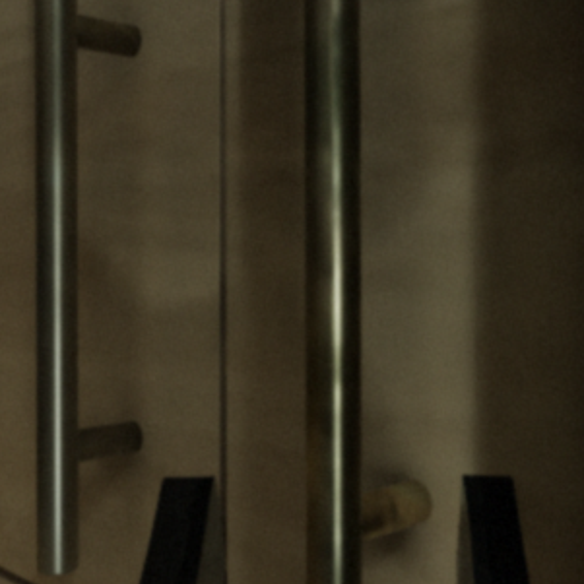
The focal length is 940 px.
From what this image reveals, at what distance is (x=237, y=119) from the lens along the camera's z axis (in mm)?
268

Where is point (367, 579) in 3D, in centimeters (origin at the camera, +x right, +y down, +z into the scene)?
(1.9, 7.1, 23.5)

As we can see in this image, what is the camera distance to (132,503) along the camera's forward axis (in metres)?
0.313

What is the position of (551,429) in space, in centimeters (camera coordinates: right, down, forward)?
(5.4, 2.9, 19.4)

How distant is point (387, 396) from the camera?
0.229m

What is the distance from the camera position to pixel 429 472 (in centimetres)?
21.9

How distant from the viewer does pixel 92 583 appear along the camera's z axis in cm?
33.3

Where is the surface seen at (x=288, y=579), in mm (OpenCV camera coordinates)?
(-1, 77, 257)

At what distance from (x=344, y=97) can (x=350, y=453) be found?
0.074 meters

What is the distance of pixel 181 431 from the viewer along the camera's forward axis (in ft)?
0.959

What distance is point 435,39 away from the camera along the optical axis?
8.42 inches

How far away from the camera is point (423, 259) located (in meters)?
0.219

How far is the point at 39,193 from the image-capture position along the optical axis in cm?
28.7
